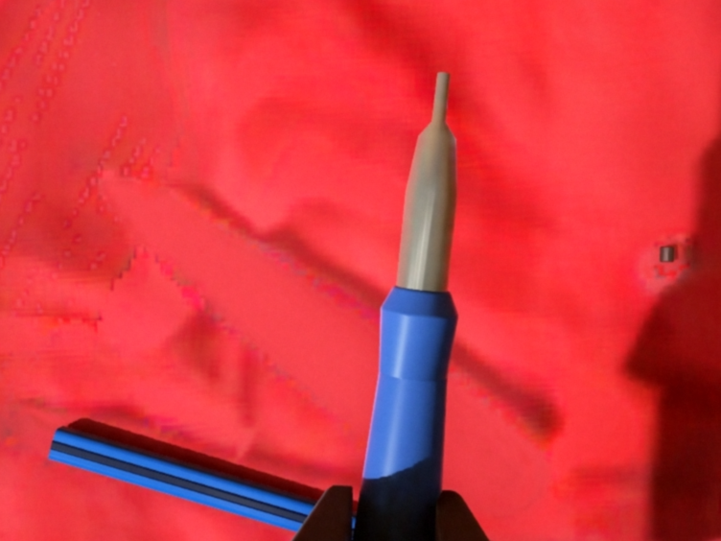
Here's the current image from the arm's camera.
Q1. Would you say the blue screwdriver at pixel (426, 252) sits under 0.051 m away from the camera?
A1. no

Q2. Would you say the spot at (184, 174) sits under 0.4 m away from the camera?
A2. yes

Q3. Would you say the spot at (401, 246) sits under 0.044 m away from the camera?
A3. no

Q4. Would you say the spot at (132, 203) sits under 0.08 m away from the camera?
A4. no

